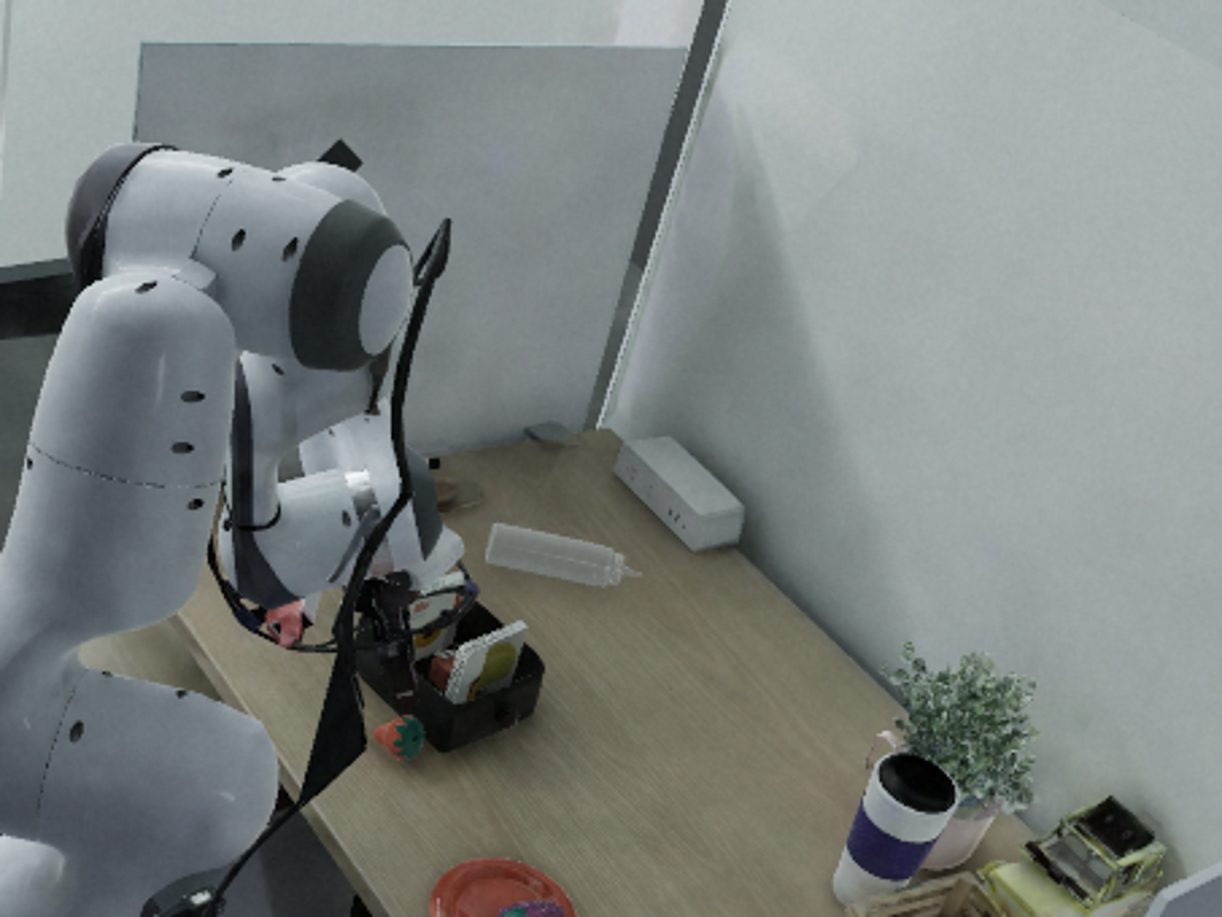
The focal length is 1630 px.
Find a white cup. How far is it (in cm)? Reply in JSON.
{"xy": [888, 848], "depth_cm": 160.1}
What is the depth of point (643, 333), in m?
2.269
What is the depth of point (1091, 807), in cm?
174.6
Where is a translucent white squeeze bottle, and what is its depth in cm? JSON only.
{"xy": [548, 546], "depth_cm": 195.4}
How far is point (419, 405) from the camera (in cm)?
209.2
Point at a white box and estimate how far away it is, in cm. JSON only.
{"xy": [700, 505], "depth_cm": 210.7}
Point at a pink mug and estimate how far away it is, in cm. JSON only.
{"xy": [999, 732], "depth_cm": 167.7}
